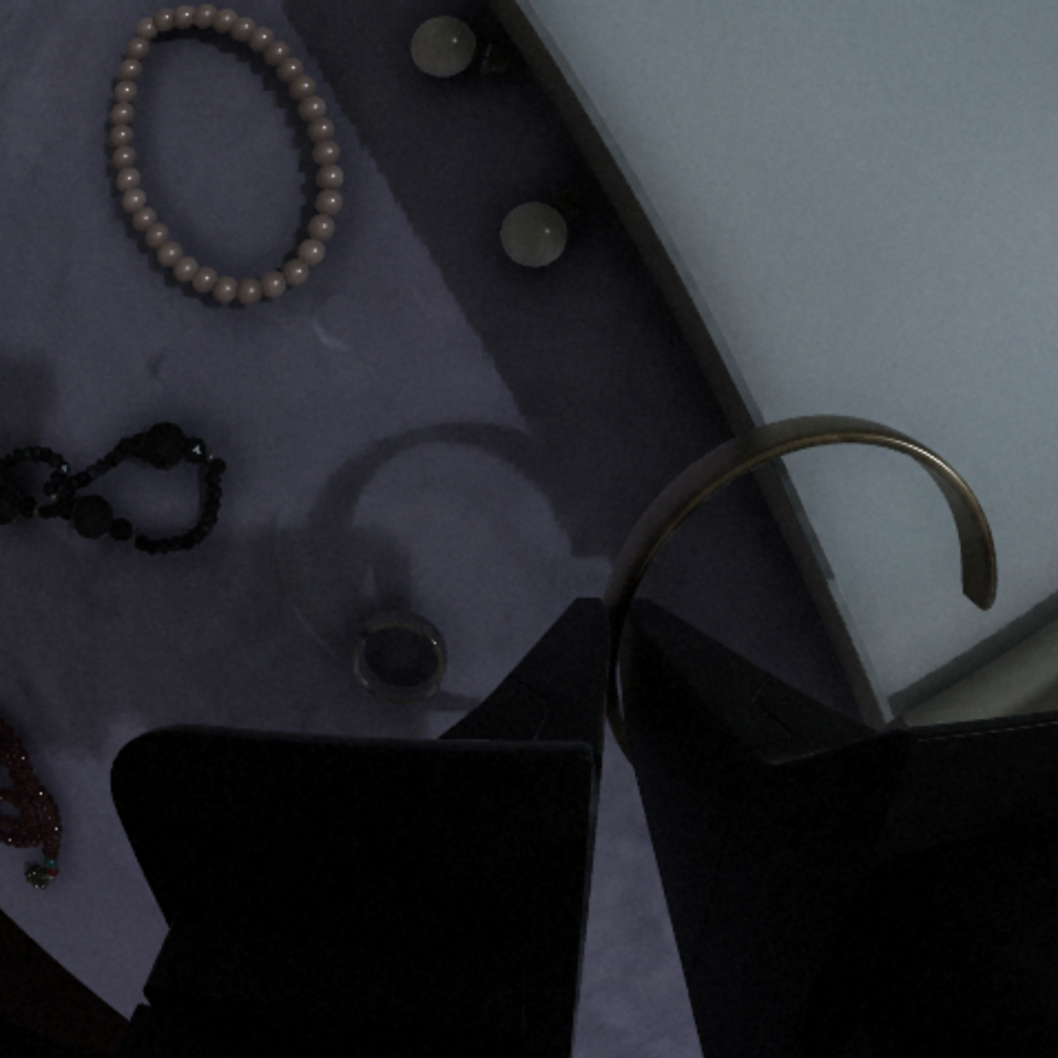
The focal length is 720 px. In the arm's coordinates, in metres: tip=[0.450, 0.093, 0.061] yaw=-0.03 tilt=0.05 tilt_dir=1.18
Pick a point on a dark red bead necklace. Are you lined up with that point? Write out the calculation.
Dark red bead necklace: pixel (18, 773)
Going straight down, the gripper lands at: (579, 529)
Error right in the picture ≈ -0.172 m
Error up in the picture ≈ -0.080 m
Picture right, in the arm's axes = (cos(yaw), sin(yaw)) = (cos(-0.03), sin(-0.03)) = (1.000, -0.030)
Picture up, in the arm's axes = (-sin(yaw), cos(yaw)) = (0.030, 1.000)
Move = error right · picture right + error up · picture up = -0.172 · (1.000, -0.030) + (-0.080) · (0.030, 1.000) = (-0.174, -0.075) m
Target = tip + move = (0.450, 0.093) + (-0.174, -0.075) = (0.276, 0.018) m
Distance to move = √((-0.174)² + (-0.075)²) = 0.189 m
Lined up (within 0.02 m)? 0.189 ≥ 0.02, so no
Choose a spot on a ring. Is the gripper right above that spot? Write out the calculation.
Ring: pixel (395, 693)
Going straight down, the gripper lands at: (579, 529)
Error right in the picture ≈ -0.043 m
Error up in the picture ≈ -0.039 m
Picture right, in the arm's axes = (cos(yaw), sin(yaw)) = (cos(-0.03), sin(-0.03)) = (1.000, -0.030)
Picture up, in the arm's axes = (-sin(yaw), cos(yaw)) = (0.030, 1.000)
Move = error right · picture right + error up · picture up = -0.043 · (1.000, -0.030) + (-0.039) · (0.030, 1.000) = (-0.044, -0.038) m
Target = tip + move = (0.450, 0.093) + (-0.044, -0.038) = (0.406, 0.055) m
Distance to move = √((-0.044)² + (-0.038)²) = 0.058 m
Lined up (within 0.02 m)? 0.058 ≥ 0.02, so no
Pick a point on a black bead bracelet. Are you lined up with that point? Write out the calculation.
Black bead bracelet: pixel (7, 505)
Going straight down, the gripper lands at: (579, 529)
Error right in the picture ≈ -0.141 m
Error up in the picture ≈ 0.008 m
Picture right, in the arm's axes = (cos(yaw), sin(yaw)) = (cos(-0.03), sin(-0.03)) = (1.000, -0.030)
Picture up, in the arm's axes = (-sin(yaw), cos(yaw)) = (0.030, 1.000)
Move = error right · picture right + error up · picture up = -0.141 · (1.000, -0.030) + 0.008 · (0.030, 1.000) = (-0.141, 0.012) m
Target = tip + move = (0.450, 0.093) + (-0.141, 0.012) = (0.309, 0.105) m
Distance to move = √((-0.141)² + 0.012²) = 0.142 m
Lined up (within 0.02 m)? 0.142 ≥ 0.02, so no
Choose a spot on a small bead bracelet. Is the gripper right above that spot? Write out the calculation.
Small bead bracelet: pixel (310, 246)
Going straight down, the gripper lands at: (579, 529)
Error right in the picture ≈ -0.056 m
Error up in the picture ≈ 0.061 m
Picture right, in the arm's axes = (cos(yaw), sin(yaw)) = (cos(-0.03), sin(-0.03)) = (1.000, -0.030)
Picture up, in the arm's axes = (-sin(yaw), cos(yaw)) = (0.030, 1.000)
Move = error right · picture right + error up · picture up = -0.056 · (1.000, -0.030) + 0.061 · (0.030, 1.000) = (-0.054, 0.063) m
Target = tip + move = (0.450, 0.093) + (-0.054, 0.063) = (0.396, 0.156) m
Distance to move = √((-0.054)² + 0.063²) = 0.083 m
Lined up (within 0.02 m)? 0.083 ≥ 0.02, so no
